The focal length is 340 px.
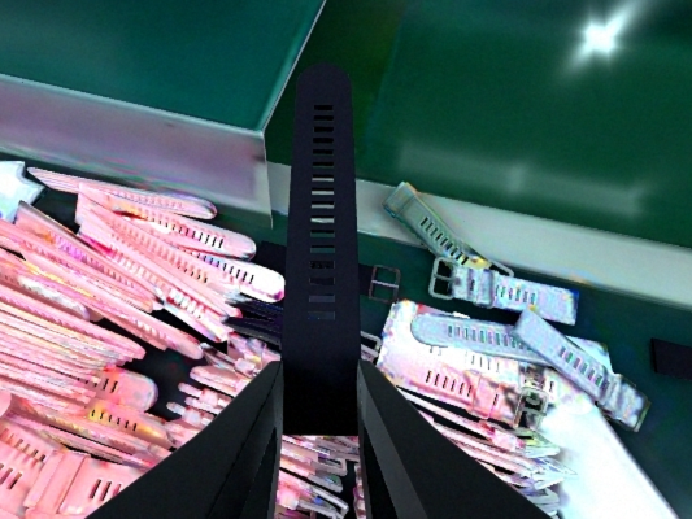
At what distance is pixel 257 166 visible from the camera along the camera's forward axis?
0.18 metres

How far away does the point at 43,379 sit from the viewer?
15.3cm

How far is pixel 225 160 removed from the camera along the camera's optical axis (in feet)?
0.61

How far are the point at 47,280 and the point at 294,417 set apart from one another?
0.19 metres

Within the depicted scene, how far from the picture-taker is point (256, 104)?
16.9 centimetres

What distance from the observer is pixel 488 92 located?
304mm

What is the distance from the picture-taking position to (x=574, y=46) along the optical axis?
13.16 inches

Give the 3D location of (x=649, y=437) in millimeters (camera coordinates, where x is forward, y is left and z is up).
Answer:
(209, -173, -102)

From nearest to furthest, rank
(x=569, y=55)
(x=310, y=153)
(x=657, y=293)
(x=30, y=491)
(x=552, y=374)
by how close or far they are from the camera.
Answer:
(x=310, y=153) → (x=30, y=491) → (x=552, y=374) → (x=657, y=293) → (x=569, y=55)

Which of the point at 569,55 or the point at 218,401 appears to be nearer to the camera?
the point at 218,401

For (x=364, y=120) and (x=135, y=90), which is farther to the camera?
(x=364, y=120)

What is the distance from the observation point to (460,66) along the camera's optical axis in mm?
312

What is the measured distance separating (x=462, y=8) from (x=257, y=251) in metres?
0.32

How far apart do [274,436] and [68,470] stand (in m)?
0.14

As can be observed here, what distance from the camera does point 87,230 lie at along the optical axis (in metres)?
0.20

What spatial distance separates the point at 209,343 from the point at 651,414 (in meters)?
0.27

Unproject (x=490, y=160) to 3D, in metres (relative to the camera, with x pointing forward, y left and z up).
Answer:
(0.277, -0.112, 0.078)
